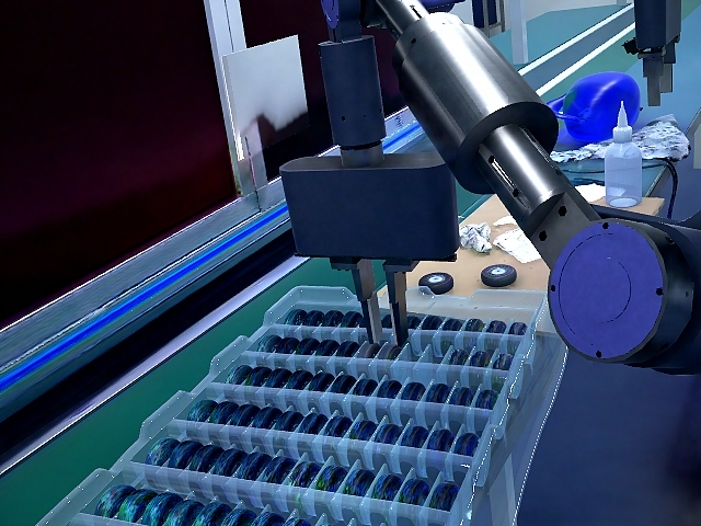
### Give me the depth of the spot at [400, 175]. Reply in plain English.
The z-distance from the camera to the spot at [400, 175] is 60.4 cm.

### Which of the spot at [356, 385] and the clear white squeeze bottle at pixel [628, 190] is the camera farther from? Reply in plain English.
Checking the spot at [356, 385] against the clear white squeeze bottle at pixel [628, 190], the farther from the camera turns out to be the clear white squeeze bottle at pixel [628, 190].

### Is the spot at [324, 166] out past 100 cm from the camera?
no

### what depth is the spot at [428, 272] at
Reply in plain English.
The spot at [428, 272] sits 96.4 cm from the camera.

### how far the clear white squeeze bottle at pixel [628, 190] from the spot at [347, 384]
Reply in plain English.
The straight-line distance between the clear white squeeze bottle at pixel [628, 190] and the spot at [347, 384] is 59.3 cm.

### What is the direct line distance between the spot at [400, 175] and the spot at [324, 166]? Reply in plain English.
Between the spot at [400, 175] and the spot at [324, 166], the distance is 7.8 cm.

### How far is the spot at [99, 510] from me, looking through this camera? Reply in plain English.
From the viewpoint of this photo, the spot at [99, 510] is 56.0 cm away.

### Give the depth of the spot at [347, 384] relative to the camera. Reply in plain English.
The spot at [347, 384] appears at a camera distance of 66.9 cm.

